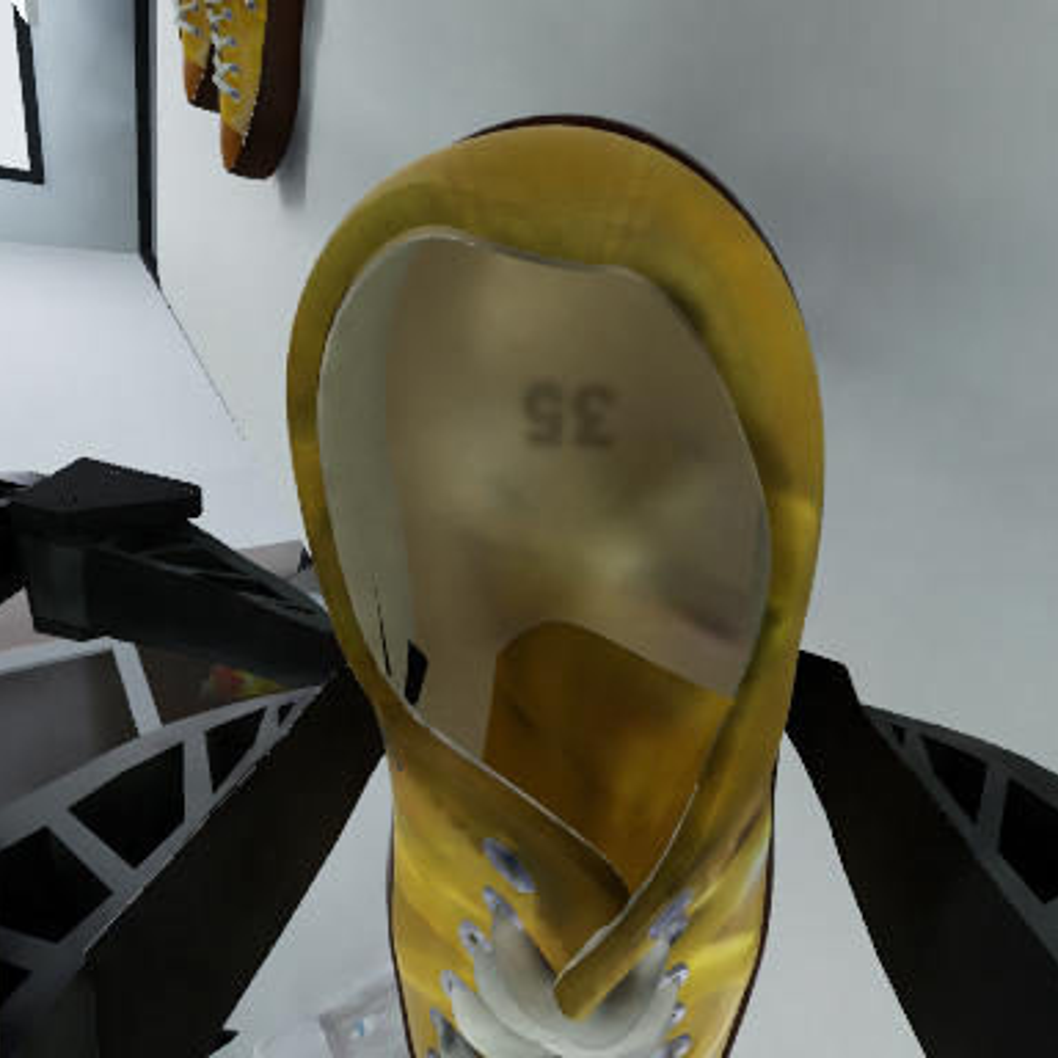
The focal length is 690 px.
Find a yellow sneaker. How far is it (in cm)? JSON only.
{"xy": [527, 475], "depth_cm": 10.7}
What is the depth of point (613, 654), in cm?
7.5
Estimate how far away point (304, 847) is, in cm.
9.1
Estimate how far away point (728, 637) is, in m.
0.120
